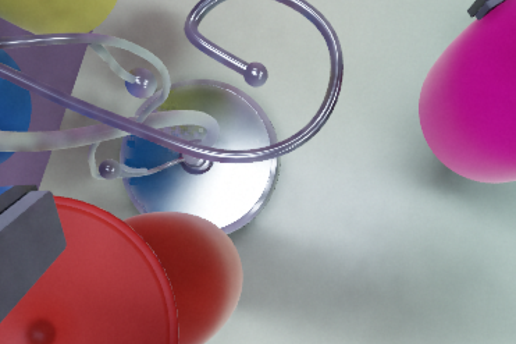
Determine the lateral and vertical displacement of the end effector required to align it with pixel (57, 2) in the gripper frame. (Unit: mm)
Left by 126 mm, up by 27 mm
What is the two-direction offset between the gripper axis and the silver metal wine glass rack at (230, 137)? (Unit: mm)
Left by 59 mm, down by 89 mm
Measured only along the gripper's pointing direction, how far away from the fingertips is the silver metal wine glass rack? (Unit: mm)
~338 mm
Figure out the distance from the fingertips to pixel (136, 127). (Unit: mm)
~69 mm
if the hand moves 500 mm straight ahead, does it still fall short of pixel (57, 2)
No
